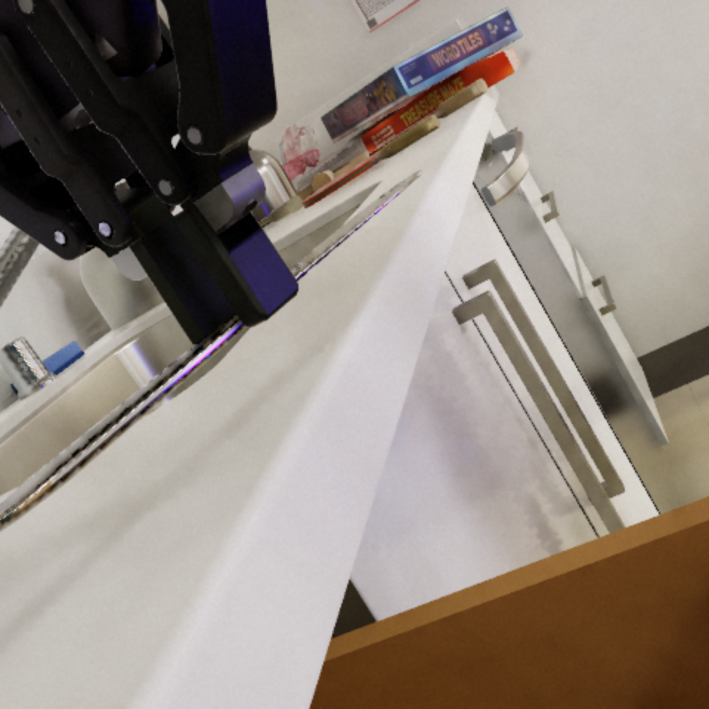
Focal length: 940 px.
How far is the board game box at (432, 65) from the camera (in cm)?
185.0
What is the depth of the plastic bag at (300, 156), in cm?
197.0
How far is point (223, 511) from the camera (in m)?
0.241
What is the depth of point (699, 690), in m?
0.264
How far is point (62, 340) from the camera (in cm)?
135.0
